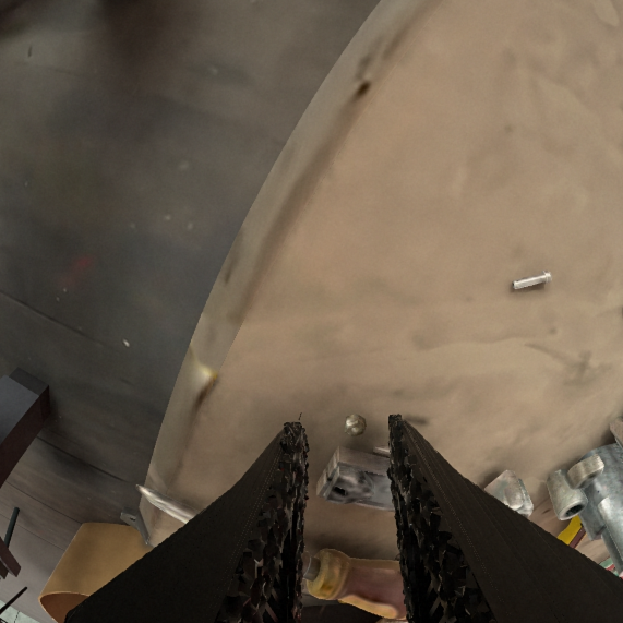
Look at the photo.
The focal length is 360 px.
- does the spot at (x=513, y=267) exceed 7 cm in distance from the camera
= Yes.
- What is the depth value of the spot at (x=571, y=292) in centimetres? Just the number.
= 8.9
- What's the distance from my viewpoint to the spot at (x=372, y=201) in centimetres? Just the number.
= 8.3
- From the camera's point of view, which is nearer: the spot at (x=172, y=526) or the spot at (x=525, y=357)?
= spot at (x=525, y=357)
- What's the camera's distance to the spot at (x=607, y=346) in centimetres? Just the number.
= 9.6
